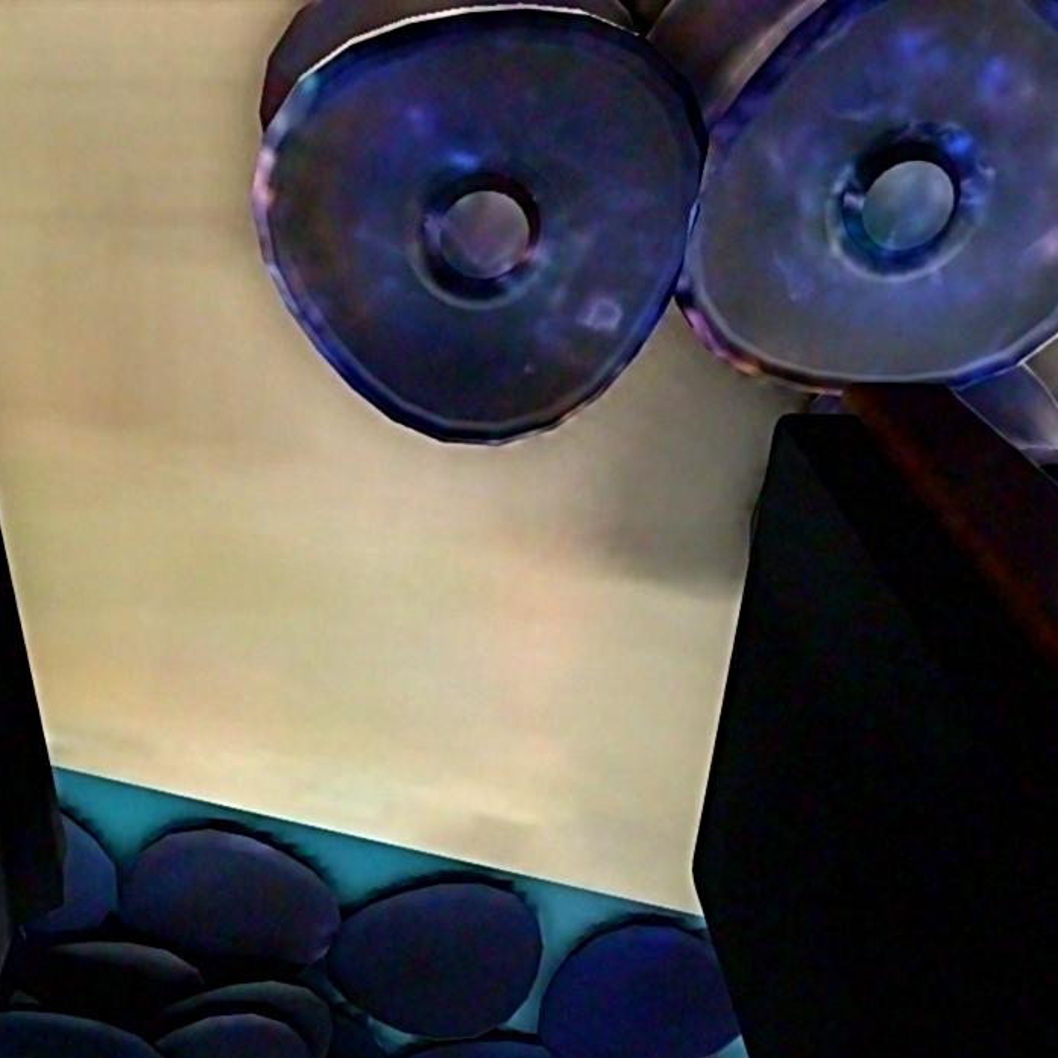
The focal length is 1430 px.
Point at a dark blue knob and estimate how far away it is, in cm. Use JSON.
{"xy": [532, 196], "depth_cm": 7.3}
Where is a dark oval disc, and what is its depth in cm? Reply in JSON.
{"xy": [456, 960], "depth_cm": 13.0}
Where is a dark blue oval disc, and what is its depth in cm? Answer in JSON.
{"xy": [664, 1013], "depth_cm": 13.4}
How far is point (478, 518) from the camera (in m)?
0.106
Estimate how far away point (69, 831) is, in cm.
12.3
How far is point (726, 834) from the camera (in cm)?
6.5
